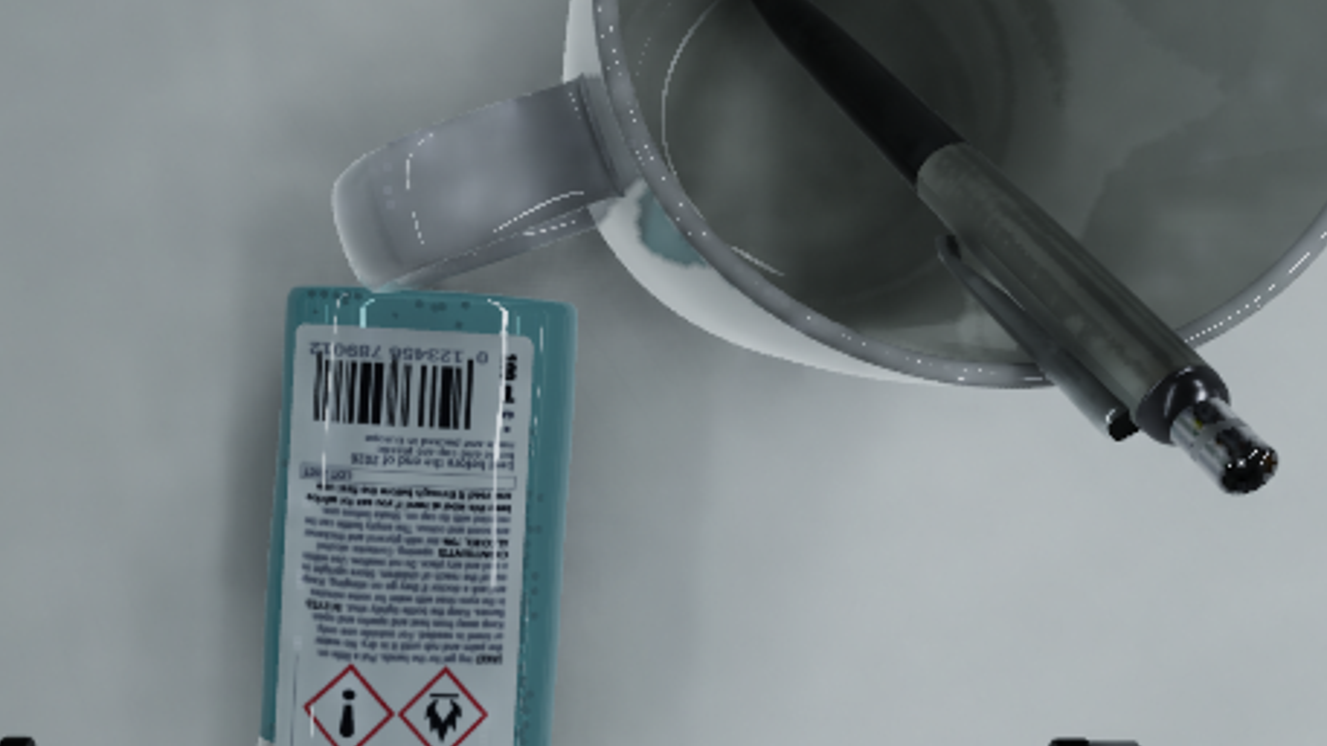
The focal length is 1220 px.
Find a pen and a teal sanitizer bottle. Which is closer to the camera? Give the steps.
Pen: pixel (1154, 370), depth ≈ 11.8 cm
Teal sanitizer bottle: pixel (416, 457), depth ≈ 19.4 cm
Comparison: 11.8 < 19.4
Closer: pen
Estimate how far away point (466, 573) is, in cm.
19.5
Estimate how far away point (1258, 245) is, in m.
0.140
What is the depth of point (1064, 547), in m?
0.232
